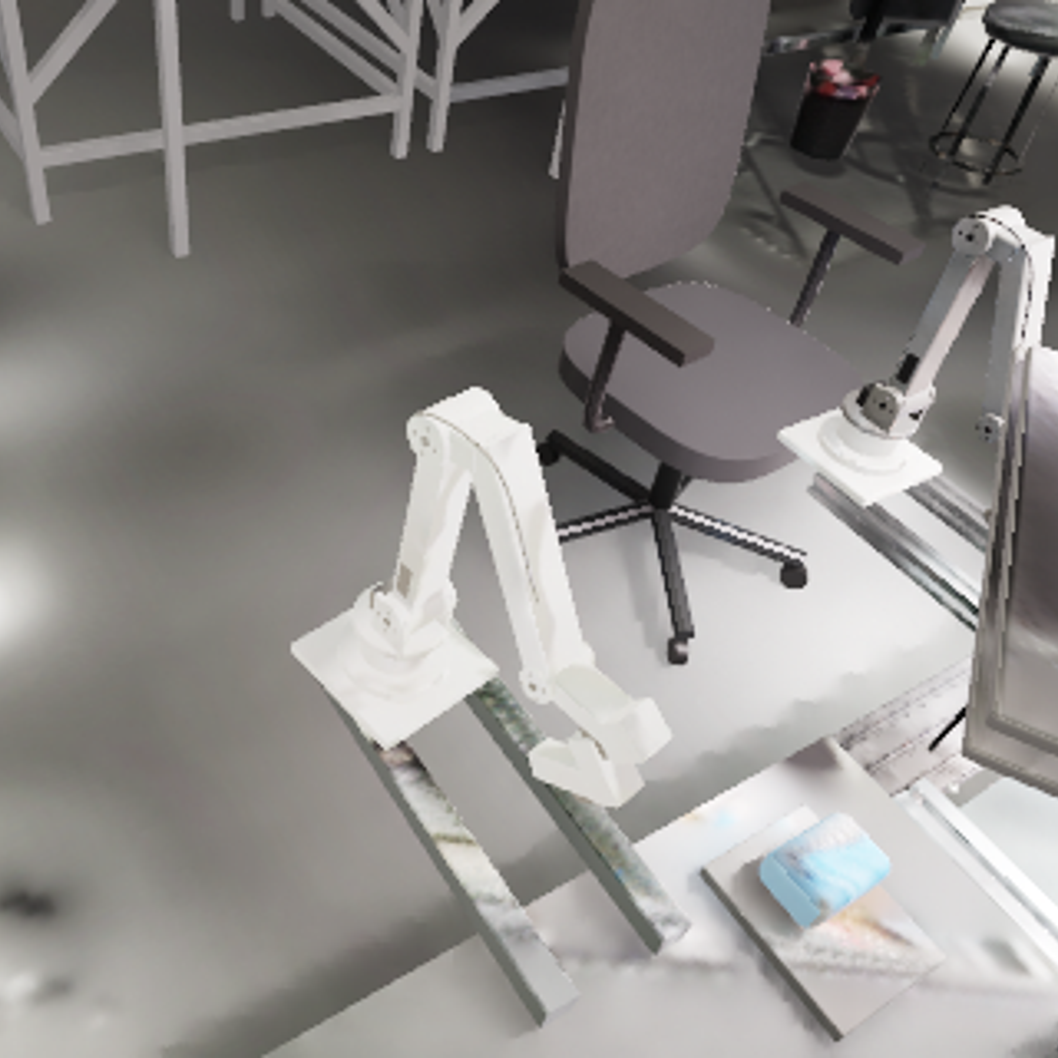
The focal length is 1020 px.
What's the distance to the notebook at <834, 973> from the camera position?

77.4 cm

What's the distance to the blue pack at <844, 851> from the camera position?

80.3 cm

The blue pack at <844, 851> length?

9.0 cm

